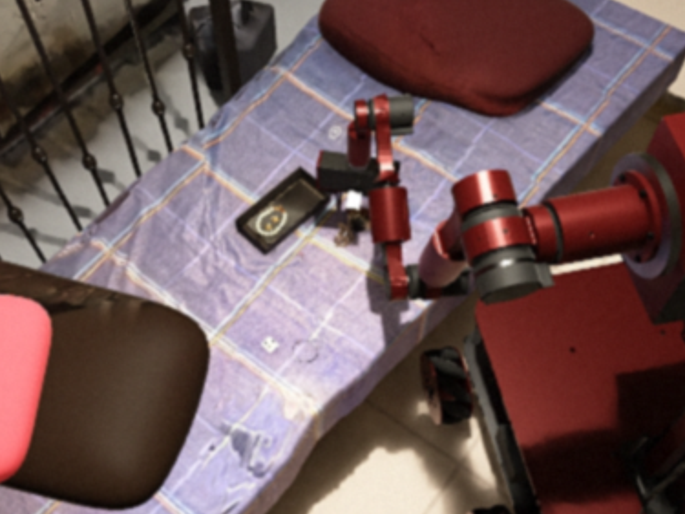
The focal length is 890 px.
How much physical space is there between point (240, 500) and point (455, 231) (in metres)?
0.658

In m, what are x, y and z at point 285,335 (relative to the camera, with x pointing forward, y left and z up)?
(1.782, 0.115, -0.158)

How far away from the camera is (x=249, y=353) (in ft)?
5.791

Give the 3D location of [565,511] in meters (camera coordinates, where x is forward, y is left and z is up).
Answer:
(1.684, -0.417, -0.477)

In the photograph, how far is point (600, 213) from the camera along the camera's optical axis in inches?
47.71

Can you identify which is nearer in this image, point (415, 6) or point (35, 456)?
point (35, 456)

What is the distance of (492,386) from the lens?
2.010 metres

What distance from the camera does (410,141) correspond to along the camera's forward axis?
6.670 feet

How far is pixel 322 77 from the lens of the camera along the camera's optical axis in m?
2.126

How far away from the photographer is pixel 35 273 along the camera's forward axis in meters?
1.674

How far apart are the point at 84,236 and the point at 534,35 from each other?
1.103 meters

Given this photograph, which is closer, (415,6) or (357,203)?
(357,203)

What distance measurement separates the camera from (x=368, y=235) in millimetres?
1912

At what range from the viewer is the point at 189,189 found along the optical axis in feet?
6.484

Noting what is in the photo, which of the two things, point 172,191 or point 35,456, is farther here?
point 172,191

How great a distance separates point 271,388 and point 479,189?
688mm

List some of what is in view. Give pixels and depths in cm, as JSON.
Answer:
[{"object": "black box", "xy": [256, 238], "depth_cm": 191.2}, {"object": "maroon cushion", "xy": [481, 59], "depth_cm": 199.4}]

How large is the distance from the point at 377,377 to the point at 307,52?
822mm
